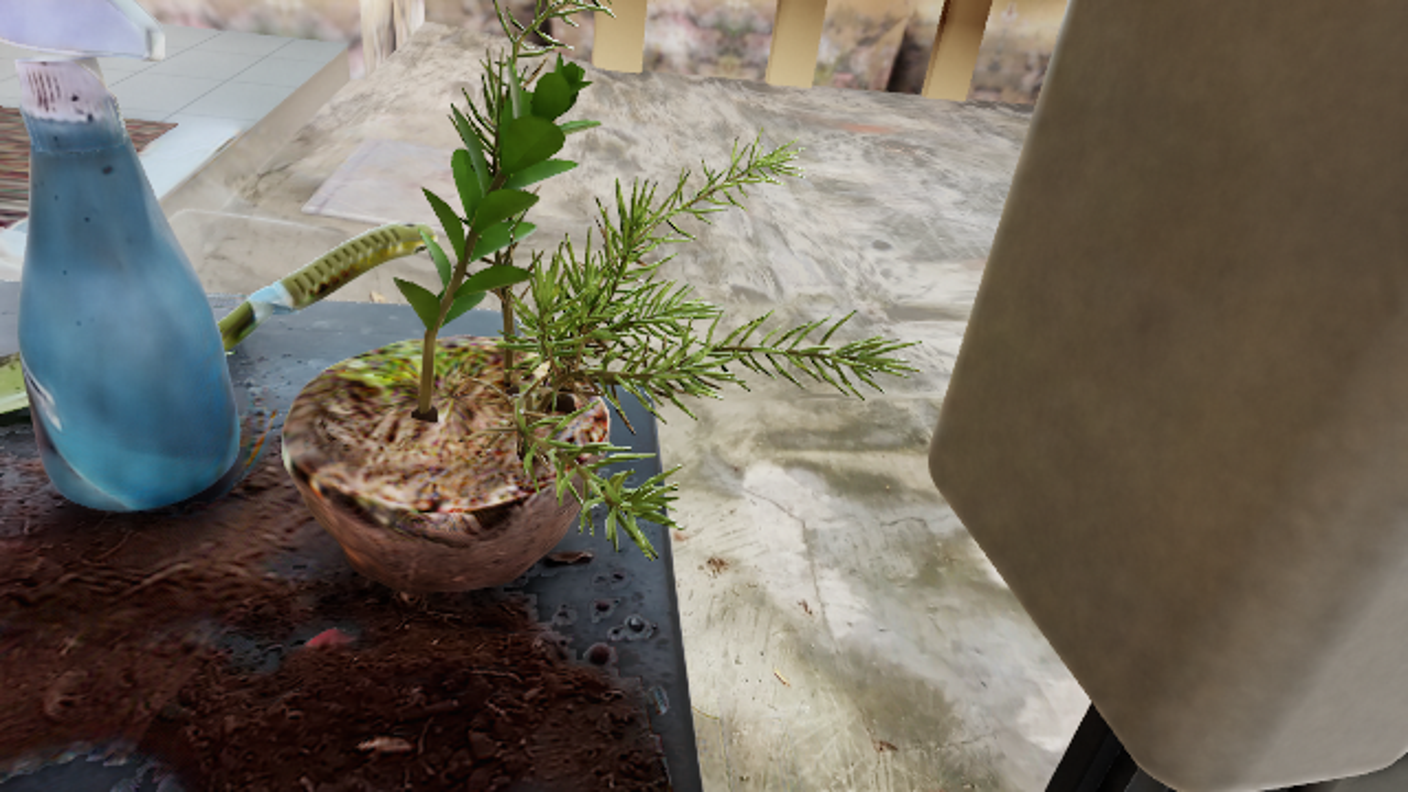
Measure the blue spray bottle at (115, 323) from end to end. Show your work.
Actual size ~ 16.6 cm
Edges: (80, 151), (154, 507)
Size in pixels = sqrt((154 - 80)**2 + (507 - 151)**2) = 364 px
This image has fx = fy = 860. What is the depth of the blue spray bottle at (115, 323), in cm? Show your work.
Depth = focal length * actual size / size in pixels = 860 * 16.6 / 364 = 39.2 cm
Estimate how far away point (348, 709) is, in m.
0.34
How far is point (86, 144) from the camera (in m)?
0.35
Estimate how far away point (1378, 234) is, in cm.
17.7
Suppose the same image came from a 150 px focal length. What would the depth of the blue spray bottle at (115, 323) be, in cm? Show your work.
Depth = focal length * actual size / size in pixels = 150 * 16.6 / 364 = 6.8 cm
